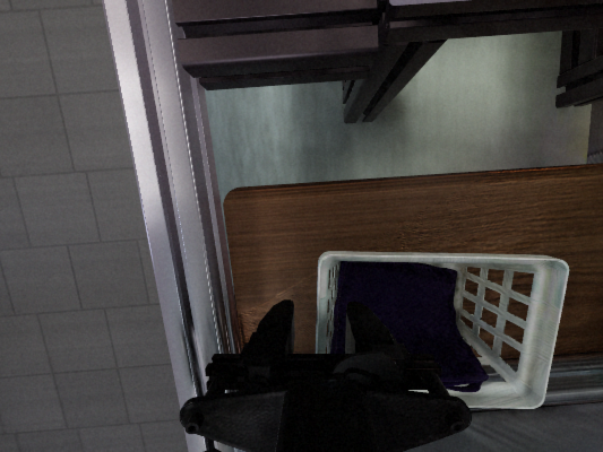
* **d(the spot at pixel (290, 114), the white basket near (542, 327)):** 0.31 m.
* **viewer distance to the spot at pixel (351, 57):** 0.15 m.
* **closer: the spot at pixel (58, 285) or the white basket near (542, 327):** The white basket near (542, 327).
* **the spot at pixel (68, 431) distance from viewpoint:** 1.29 m.
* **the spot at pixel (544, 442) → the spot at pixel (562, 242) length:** 0.15 m.
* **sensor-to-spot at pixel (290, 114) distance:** 0.31 m.
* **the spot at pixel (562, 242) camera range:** 0.19 m.
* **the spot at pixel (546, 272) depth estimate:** 0.14 m.
